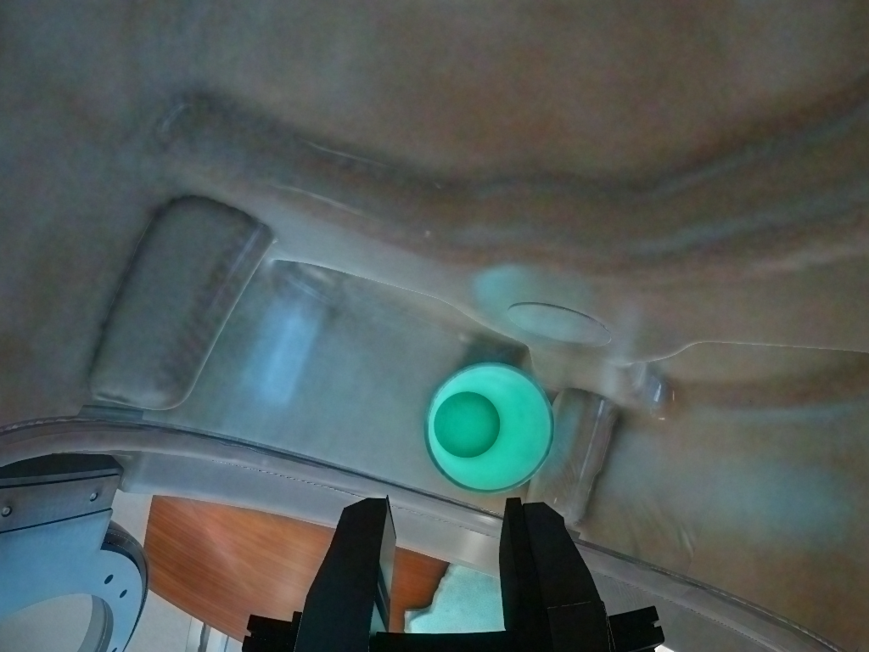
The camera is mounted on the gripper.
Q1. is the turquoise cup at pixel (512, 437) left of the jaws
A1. Nope.

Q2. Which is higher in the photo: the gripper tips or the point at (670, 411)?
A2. The point at (670, 411).

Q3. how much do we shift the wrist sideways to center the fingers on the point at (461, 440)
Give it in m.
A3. 0.010 metres to the right.

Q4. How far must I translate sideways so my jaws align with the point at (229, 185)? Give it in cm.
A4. 5.3 centimetres to the left.

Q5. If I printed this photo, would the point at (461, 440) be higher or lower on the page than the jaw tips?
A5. Higher.

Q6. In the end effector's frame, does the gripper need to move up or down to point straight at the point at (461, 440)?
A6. Down.

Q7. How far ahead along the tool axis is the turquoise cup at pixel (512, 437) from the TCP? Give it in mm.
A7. Roughly 64 millimetres.

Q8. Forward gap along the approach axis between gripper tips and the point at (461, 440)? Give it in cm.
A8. Roughly 7.9 centimetres.

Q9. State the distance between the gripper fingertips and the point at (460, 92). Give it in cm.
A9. Roughly 10.6 centimetres.

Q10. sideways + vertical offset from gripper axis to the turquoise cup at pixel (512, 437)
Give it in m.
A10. 0.033 metres to the right, then 0.034 metres down.

